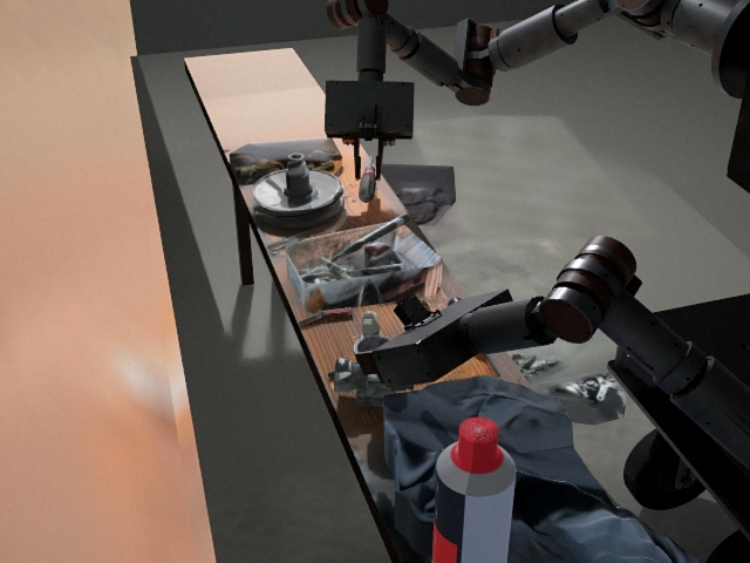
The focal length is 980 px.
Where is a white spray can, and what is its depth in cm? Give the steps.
Pixel: (469, 501)
Edge pixels: (435, 489), (514, 492)
Size in the image = √((514 − 435)² + (492 − 489)²) = 79 px
Actual size ≈ 6.6 cm
Distance from the camera = focal length × actual size / size in the image = 980 × 6.6 / 79 = 81.9 cm
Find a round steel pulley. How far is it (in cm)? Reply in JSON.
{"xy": [312, 188], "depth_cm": 162.2}
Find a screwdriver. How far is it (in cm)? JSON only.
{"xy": [369, 169], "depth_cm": 163.2}
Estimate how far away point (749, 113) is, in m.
1.423
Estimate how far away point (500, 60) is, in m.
1.783
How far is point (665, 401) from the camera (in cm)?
167.6
